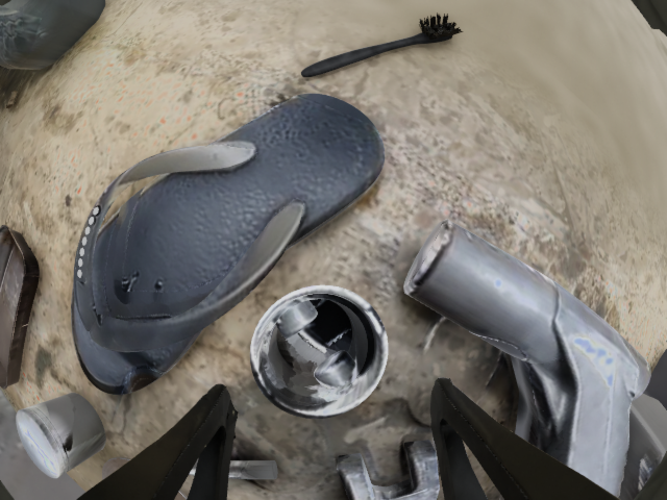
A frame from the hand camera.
1. farther from camera: the black brush near (x=340, y=60) or the steel shaft near (x=242, y=468)?
black brush
2. how far apart the steel shaft near (x=242, y=468) and the grey flip flop near (x=198, y=270)
Give it in mm. Digits only.
135
3. Does the camera see the spot at pixel (x=183, y=254) from a shorter distance than the spot at pixel (x=235, y=289)? Write 1 for yes and 0 for no.
0
4. How far apart, point to point, are the silver metal cylinder near (x=63, y=425) and the black brush near (x=340, y=60), in mm? Digits only.
343
5. The spot at pixel (x=183, y=254) from the spot at pixel (x=235, y=289), distance, in mm? Digits only.
58
